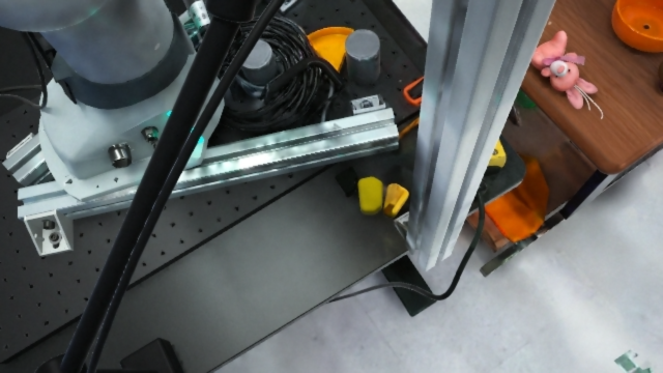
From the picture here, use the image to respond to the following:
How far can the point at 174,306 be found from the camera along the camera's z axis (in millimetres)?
663

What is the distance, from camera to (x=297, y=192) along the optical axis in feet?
2.303

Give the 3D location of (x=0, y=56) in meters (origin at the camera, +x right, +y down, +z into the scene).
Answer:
(-0.473, -0.186, 0.814)

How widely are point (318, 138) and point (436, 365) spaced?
0.797m

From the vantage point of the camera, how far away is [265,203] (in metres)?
0.690

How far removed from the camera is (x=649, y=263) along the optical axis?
1329 millimetres

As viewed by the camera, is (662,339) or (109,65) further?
(662,339)

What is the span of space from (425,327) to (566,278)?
1.152 feet

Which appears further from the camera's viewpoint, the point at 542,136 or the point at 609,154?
the point at 542,136

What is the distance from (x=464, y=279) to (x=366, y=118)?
0.787m

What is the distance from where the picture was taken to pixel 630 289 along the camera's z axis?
4.300ft

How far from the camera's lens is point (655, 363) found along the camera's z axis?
125.0 centimetres

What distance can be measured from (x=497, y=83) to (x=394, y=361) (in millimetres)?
1081

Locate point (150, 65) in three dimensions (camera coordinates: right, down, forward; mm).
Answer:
(-172, -115, 541)

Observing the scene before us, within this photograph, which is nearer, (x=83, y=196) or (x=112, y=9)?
(x=112, y=9)

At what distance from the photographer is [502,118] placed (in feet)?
1.117

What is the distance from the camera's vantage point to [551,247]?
4.462 ft
